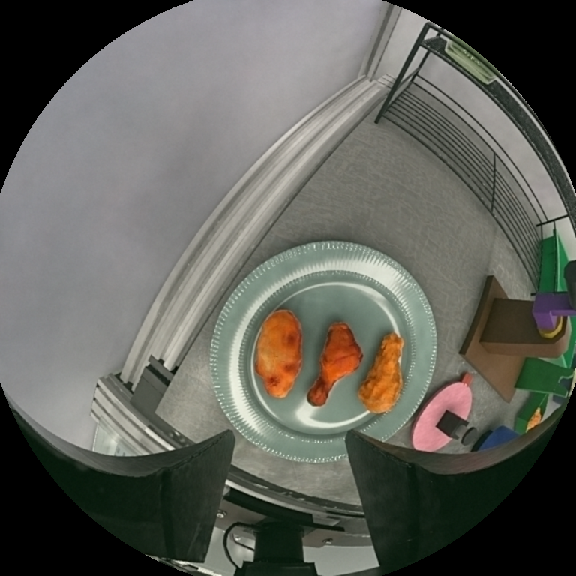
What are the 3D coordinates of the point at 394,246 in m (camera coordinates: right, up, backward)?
(0.111, 0.044, -0.196)

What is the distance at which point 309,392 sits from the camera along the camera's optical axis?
6.71 inches

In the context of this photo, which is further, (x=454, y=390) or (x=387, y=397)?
(x=454, y=390)

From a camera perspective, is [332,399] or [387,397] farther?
[332,399]

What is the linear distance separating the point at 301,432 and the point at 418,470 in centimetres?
17.1

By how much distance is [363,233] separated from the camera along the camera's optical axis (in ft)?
0.64

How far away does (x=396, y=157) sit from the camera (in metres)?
0.20

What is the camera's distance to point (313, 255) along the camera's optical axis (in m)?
0.17

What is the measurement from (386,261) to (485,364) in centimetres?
21.8

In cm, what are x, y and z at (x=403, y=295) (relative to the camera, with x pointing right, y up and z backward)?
(11.0, -0.7, -17.8)

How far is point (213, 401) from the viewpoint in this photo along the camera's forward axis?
0.18m

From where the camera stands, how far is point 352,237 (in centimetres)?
19.5

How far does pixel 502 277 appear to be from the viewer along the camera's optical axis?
20.1 cm

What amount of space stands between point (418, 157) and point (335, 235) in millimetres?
182

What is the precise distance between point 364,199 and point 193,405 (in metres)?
0.28

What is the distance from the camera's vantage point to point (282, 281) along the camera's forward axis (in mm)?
176
